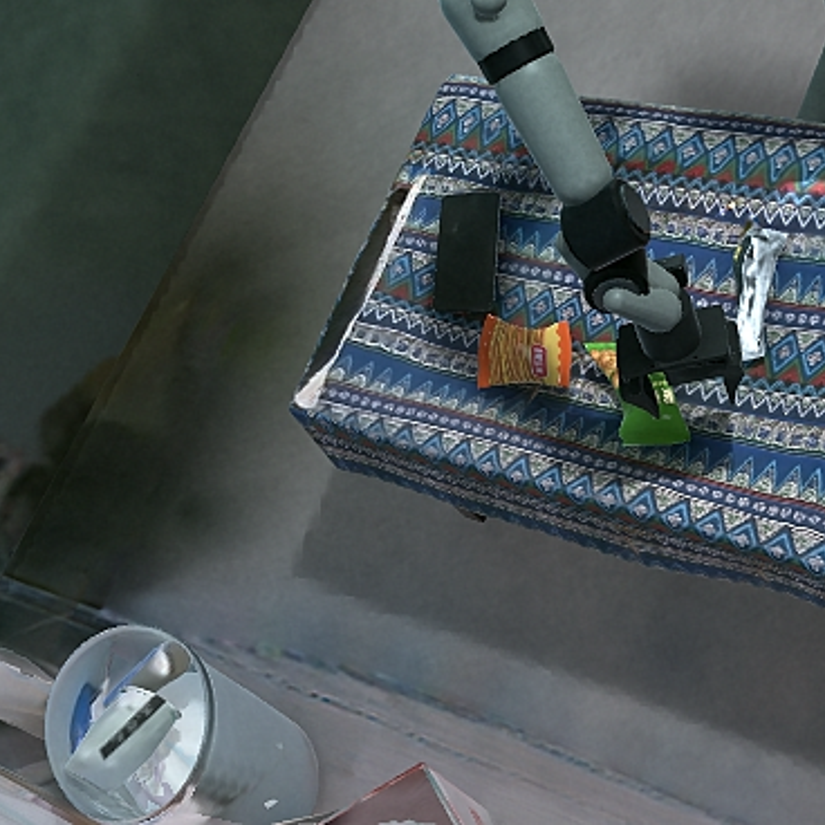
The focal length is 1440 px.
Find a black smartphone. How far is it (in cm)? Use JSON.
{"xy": [469, 276], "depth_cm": 168.9}
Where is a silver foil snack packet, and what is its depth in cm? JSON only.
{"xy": [756, 283], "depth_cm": 152.4}
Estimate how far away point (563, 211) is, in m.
1.229
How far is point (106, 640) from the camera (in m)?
1.782
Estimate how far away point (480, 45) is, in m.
1.193
